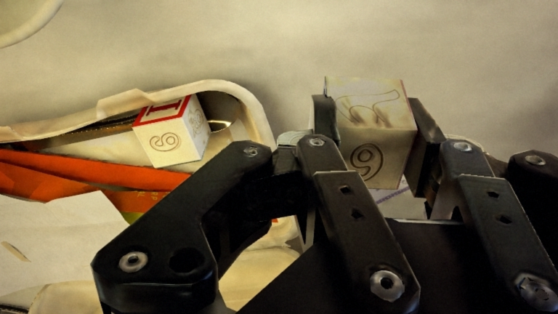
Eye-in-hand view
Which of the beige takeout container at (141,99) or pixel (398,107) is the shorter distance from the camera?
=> Pixel (398,107)
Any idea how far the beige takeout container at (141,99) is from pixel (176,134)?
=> Around 2.8cm
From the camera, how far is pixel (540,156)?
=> Around 11.9cm
